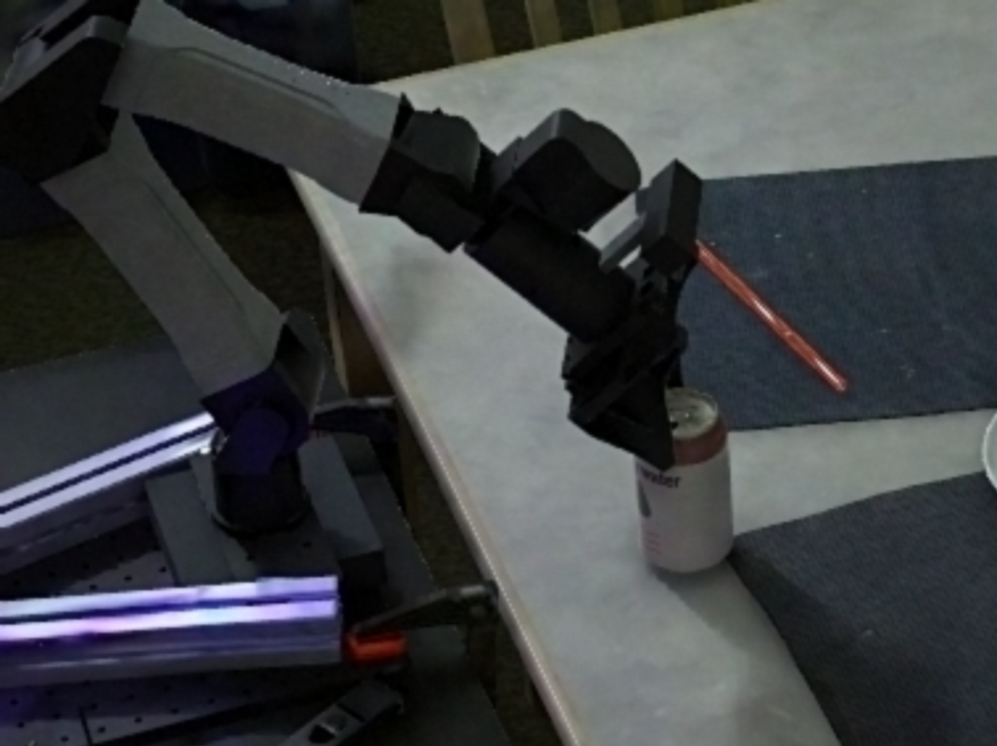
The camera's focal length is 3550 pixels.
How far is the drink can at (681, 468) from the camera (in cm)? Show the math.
True size ≈ 12.8 cm
Edge pixels: (678, 387), (687, 571)
Size in pixels = sqrt((687 - 678)^2 + (571 - 387)^2) = 184 px
Depth = focal length * true size / size in pixels = 3550 * 12.8 / 184 = 247.0 cm
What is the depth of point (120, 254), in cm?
234.3
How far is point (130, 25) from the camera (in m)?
2.28
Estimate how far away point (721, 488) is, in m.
2.43
